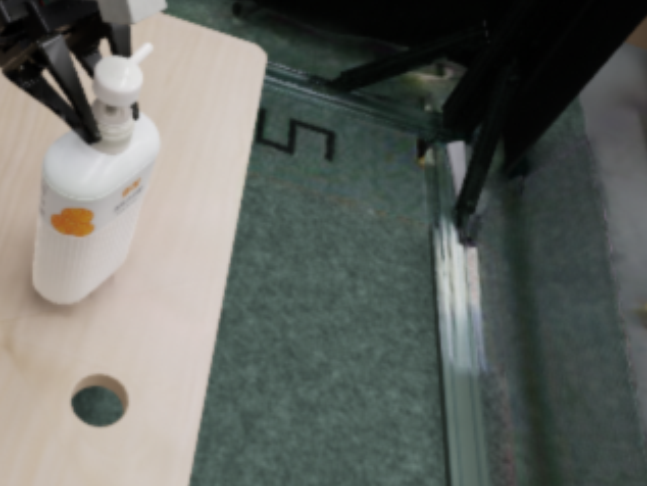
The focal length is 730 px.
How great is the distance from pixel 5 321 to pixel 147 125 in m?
0.227

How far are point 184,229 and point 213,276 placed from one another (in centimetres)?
6.2

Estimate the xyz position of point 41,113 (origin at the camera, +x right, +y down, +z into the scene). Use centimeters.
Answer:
(-30.8, -14.0, 76.4)

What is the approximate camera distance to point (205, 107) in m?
0.861

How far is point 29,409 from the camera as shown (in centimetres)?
57.5

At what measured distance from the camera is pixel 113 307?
2.168ft

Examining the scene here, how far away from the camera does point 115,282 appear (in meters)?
0.677

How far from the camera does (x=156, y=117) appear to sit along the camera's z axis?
0.823 m

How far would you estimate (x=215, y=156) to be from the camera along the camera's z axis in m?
0.821

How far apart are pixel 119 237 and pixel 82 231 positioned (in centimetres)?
6.9

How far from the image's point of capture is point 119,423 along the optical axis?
0.598 metres

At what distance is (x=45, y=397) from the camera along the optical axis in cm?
58.6

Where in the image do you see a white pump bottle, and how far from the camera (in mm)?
(84, 221), 524 mm

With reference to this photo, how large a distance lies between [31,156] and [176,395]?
0.297m

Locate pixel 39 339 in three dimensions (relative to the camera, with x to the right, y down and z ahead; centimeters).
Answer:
(-25.4, 8.5, 61.4)
